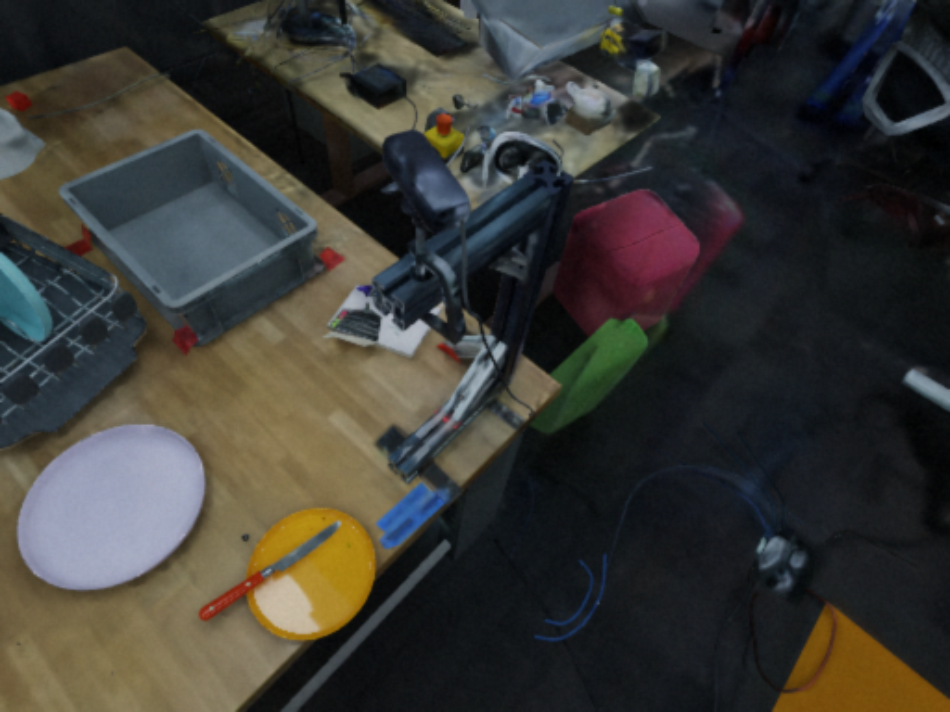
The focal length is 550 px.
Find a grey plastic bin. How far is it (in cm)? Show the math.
Pixel: (158, 217)
Edge pixels: (132, 155), (270, 303)
Apparent size = √((270 − 132)² + (303 − 155)²) = 202 px
Physical size ≈ 40.9 cm
Distance = focal length × physical size ÷ apparent size = 550 × 40.9 ÷ 202 = 111.4 cm
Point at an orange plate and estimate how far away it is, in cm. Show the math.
Pixel: (294, 594)
Edge pixels: (269, 532), (354, 617)
Apparent size = √((354 − 269)² + (617 − 532)²) = 120 px
Physical size ≈ 17.7 cm
Distance = focal length × physical size ÷ apparent size = 550 × 17.7 ÷ 120 = 81.1 cm
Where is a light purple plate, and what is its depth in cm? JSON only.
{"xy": [67, 536], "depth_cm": 78.1}
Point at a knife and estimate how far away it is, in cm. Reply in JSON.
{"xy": [218, 607], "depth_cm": 72.7}
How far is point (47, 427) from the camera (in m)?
0.853
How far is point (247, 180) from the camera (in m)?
1.091
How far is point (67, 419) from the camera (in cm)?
86.2
